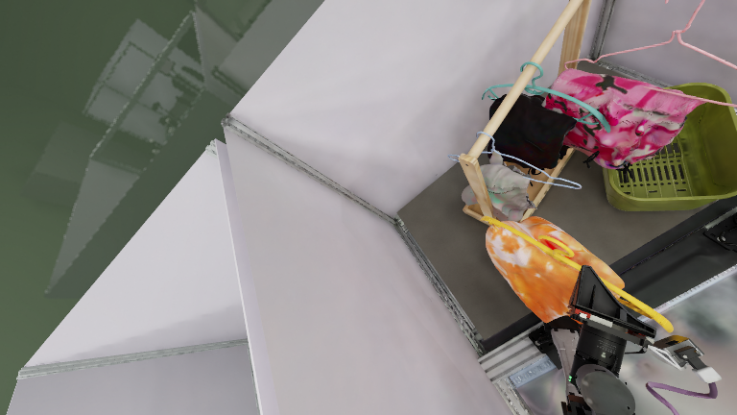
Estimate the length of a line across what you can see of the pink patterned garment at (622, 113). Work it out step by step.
Real span ≈ 25.4 cm
Opposite edges: (610, 168), (631, 79)
Span in the image = √((631 − 610)² + (168 − 79)²) = 91 px
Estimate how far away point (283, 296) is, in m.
0.40
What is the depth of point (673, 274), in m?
0.77
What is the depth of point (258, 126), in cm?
67.8
